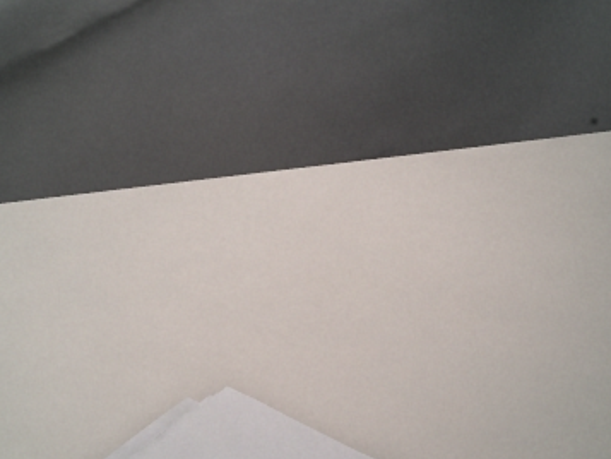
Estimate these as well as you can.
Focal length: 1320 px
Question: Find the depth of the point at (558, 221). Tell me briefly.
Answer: Its depth is about 27.0 inches.

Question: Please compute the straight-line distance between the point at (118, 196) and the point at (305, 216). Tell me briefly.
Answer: I get 4.0 inches.

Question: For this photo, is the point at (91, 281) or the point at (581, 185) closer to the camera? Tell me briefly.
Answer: The point at (91, 281) is closer.

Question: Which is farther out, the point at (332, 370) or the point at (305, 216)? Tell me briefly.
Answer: The point at (305, 216) is the more distant one.

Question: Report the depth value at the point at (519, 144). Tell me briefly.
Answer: The camera is 30.9 inches from the point at (519, 144).

